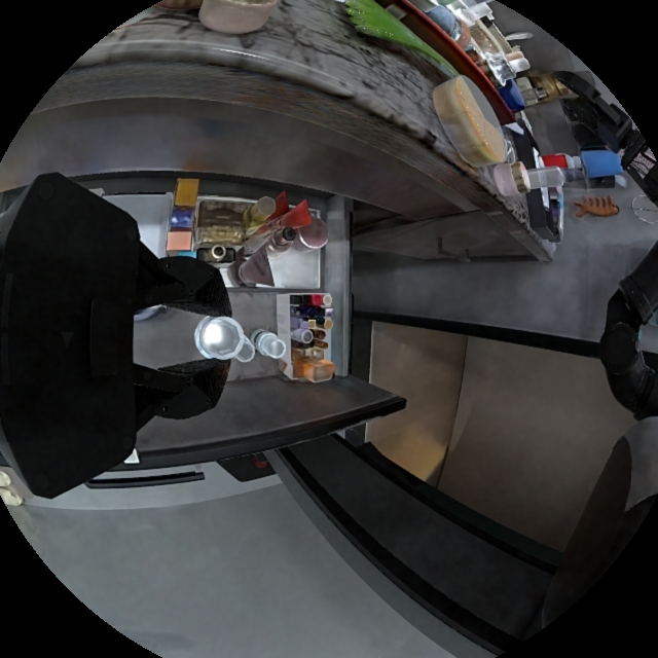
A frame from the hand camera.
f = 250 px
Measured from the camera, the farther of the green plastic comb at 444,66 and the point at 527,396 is the point at 527,396.
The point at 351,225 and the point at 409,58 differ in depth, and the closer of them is the point at 409,58.
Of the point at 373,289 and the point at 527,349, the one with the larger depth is the point at 527,349.
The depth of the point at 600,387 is 89.5 centimeters.
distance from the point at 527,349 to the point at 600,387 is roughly 62.2 centimeters
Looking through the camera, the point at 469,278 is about 64.7 centimeters away.
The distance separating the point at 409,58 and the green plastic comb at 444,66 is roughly 3.0 centimeters.
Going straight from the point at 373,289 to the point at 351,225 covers 54.5 centimeters.
